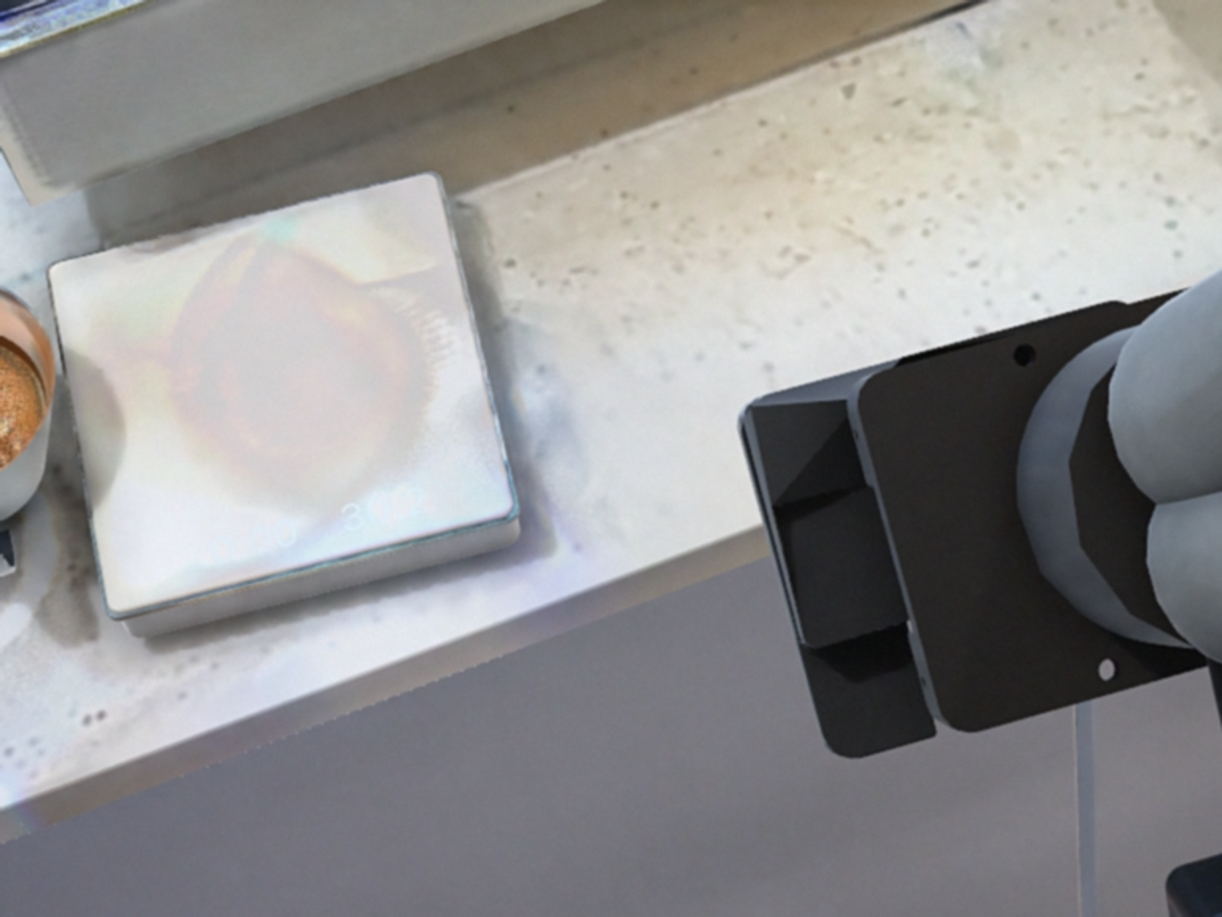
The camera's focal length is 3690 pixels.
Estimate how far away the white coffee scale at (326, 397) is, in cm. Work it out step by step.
Physical span ≈ 12.1 cm
Opposite edges: (78, 454), (483, 357)
Span in the image = √((483 − 78)² + (454 − 357)²) = 416 px
Depth = focal length × physical span / span in the image = 3690 × 12.1 / 416 = 107.3 cm
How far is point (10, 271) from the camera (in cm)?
112.7
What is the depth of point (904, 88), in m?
1.133
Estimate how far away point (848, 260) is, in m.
1.107
